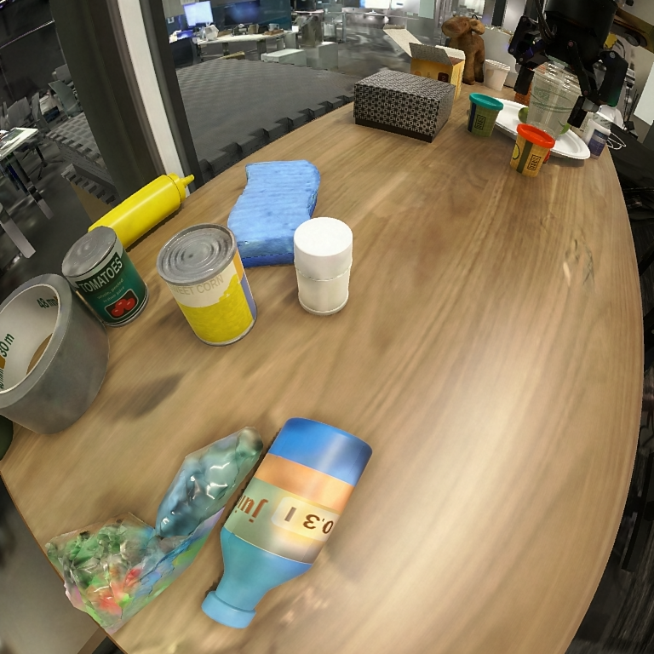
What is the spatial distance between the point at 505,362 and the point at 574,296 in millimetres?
110

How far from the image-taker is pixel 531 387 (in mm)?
185

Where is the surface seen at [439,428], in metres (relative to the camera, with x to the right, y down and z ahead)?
(0.064, 0.058, 0.174)

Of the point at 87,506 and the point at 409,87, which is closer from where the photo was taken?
the point at 87,506

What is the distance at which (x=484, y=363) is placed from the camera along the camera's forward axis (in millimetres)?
195

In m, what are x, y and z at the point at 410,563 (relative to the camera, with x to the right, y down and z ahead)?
(0.043, 0.120, 0.134)

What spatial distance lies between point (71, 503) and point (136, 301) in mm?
148

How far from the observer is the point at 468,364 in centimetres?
19.5

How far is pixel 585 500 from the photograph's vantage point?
14.1cm

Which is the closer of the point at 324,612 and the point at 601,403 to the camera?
the point at 324,612

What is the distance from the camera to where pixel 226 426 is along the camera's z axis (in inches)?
6.91

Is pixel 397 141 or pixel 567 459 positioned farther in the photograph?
pixel 397 141

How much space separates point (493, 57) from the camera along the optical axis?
54.4cm

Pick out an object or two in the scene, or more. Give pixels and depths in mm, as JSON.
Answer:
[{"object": "grey patterned block", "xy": [385, 128], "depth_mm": 369}, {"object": "teal-lidded tub", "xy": [483, 116], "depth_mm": 354}, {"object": "grey duct tape roll", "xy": [61, 382], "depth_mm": 150}, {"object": "colourful container", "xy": [310, 475], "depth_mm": 133}, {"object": "small can", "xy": [217, 295], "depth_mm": 166}]

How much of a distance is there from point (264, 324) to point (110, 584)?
18.0 cm

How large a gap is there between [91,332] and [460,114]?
1.870 ft

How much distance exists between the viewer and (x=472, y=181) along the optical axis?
0.31m

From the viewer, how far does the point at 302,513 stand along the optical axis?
12.5 centimetres
